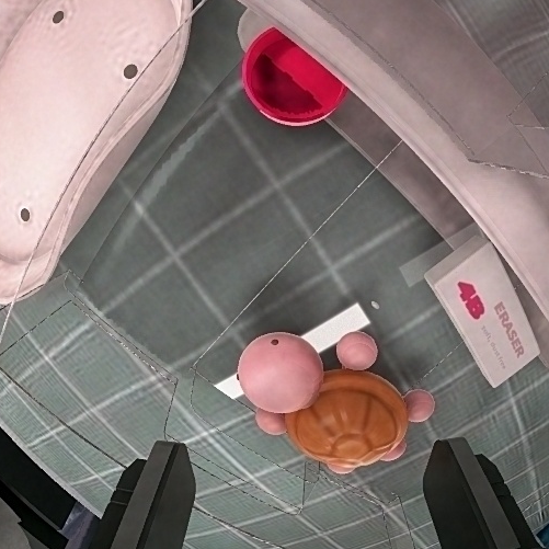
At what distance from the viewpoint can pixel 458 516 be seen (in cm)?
6.0

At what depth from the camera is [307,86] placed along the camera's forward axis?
0.105m

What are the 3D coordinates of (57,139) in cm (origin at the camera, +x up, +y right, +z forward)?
(5.4, -8.7, 12.0)

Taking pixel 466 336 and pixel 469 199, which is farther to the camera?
pixel 466 336

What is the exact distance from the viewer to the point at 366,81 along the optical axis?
0.054 metres

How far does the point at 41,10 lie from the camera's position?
102 millimetres

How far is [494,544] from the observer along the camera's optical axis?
4.6cm

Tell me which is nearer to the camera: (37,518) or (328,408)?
(328,408)

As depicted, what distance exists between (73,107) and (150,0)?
0.165ft

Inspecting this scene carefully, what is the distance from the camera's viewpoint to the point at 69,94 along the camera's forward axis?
114 millimetres

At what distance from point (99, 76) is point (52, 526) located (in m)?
0.348

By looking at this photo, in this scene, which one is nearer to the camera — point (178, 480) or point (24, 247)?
point (178, 480)

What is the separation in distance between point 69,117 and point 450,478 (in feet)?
0.558

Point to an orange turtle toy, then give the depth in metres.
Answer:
(308,400), 0.118 metres

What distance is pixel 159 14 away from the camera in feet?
0.342

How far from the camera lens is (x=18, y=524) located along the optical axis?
0.200 meters

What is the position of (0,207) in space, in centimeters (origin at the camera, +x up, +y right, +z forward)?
(3.0, -12.5, 13.0)
